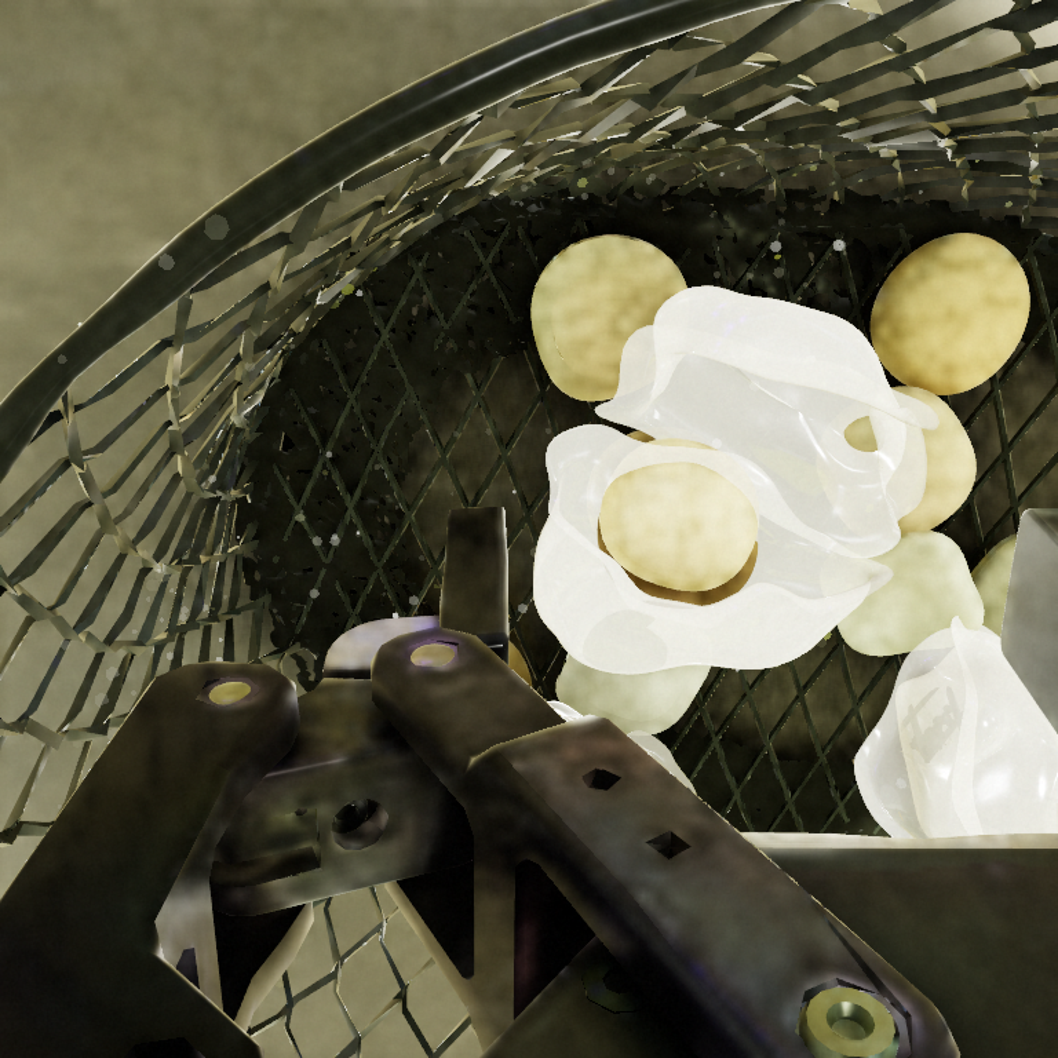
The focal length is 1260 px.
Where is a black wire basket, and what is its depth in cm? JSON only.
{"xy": [531, 54], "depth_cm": 7.8}
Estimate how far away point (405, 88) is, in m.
0.08
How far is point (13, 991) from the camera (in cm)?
8.0
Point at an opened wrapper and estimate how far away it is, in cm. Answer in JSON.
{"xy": [718, 390], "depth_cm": 19.1}
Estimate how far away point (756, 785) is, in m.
0.23
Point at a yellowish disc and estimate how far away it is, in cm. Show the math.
Location: (959, 309)
Opposite edges: (891, 374), (1012, 253)
Size in pixels = √((1012 − 891)² + (374 − 253)²) = 171 px
Physical size ≈ 2.5 cm
Depth = focal length × physical size ÷ size in pixels = 1260 × 2.5 ÷ 171 = 18.4 cm
